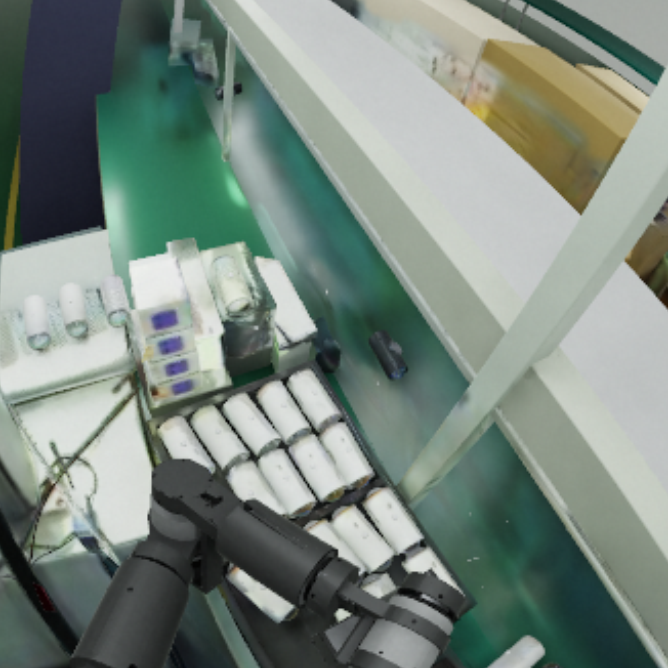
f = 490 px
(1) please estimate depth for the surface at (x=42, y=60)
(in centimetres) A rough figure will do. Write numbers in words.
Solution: One hundred thirty-nine centimetres
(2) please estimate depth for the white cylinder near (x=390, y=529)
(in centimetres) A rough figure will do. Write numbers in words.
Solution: Seventy-two centimetres
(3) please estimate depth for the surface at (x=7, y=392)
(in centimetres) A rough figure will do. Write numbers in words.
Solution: Eighty-two centimetres
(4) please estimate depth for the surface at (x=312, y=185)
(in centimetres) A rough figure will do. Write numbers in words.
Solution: One hundred forty-three centimetres
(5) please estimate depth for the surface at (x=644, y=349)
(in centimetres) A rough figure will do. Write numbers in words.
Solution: Sixty-one centimetres
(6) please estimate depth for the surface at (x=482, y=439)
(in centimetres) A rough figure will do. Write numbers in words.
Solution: Ninety-nine centimetres
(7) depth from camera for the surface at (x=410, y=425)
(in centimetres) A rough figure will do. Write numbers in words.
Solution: Ninety-nine centimetres
